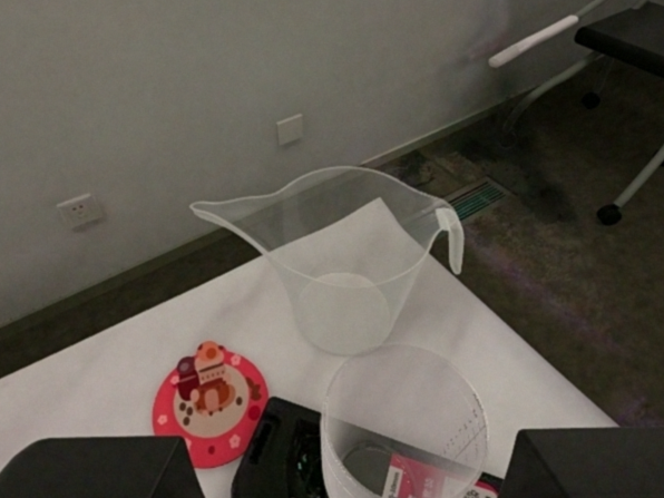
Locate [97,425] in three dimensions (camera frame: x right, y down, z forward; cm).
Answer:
(-22.5, 16.9, 40.1)

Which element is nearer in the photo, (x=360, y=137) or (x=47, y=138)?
(x=47, y=138)

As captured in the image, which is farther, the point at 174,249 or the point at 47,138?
the point at 174,249

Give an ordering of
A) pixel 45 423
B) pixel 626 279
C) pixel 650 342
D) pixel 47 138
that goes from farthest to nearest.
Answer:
1. pixel 626 279
2. pixel 650 342
3. pixel 47 138
4. pixel 45 423

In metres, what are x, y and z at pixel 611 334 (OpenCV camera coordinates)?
(0.809, 0.251, 1.323)

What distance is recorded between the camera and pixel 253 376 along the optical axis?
438 mm

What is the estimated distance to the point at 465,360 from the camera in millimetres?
464

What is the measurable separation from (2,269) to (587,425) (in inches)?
51.33

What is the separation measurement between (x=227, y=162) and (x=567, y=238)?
46.81 inches

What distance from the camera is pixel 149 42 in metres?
0.976

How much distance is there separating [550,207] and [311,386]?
59.80 inches

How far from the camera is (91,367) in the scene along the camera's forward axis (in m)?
0.439

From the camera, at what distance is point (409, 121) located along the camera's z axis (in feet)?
5.761

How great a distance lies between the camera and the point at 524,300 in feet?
4.568

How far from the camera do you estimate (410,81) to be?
1608 mm

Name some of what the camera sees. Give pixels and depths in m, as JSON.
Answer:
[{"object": "measuring cup", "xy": [411, 429], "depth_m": 0.329}, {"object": "translucent plastic measuring jug", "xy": [338, 276], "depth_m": 0.529}]

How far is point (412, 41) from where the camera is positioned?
1486 millimetres

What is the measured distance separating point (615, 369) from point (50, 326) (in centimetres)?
163.1
